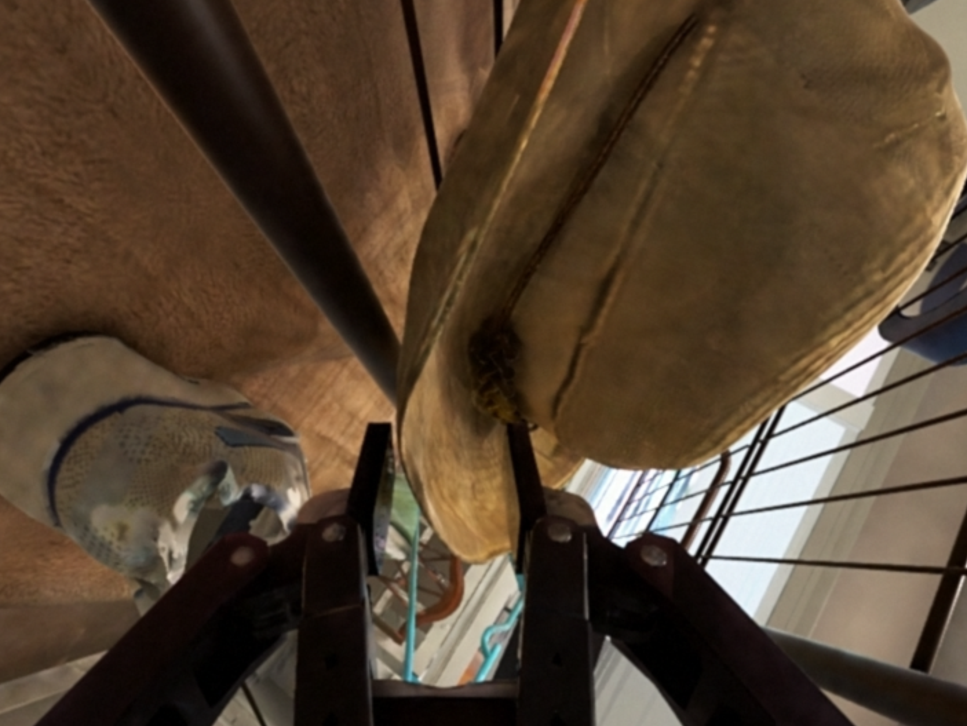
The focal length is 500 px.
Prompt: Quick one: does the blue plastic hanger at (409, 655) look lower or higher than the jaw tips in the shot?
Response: In the shot, the blue plastic hanger at (409, 655) appears lower than the jaw tips.

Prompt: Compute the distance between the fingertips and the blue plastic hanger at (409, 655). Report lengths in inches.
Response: 12.8 inches away.

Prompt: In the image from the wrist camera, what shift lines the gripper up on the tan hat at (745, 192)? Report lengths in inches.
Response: I'd say 3.2 inches right and 2.8 inches up.

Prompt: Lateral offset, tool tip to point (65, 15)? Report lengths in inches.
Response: It comes to 4.9 inches left.

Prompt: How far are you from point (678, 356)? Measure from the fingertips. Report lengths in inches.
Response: roughly 3.0 inches

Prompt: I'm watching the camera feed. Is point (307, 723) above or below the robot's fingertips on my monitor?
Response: Point (307, 723) appears below the robot's fingertips in the photo.

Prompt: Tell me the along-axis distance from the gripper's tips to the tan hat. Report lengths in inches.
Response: It's 0.7 inches.

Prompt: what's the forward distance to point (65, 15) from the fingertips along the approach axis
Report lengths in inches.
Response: 3.0 inches forward.

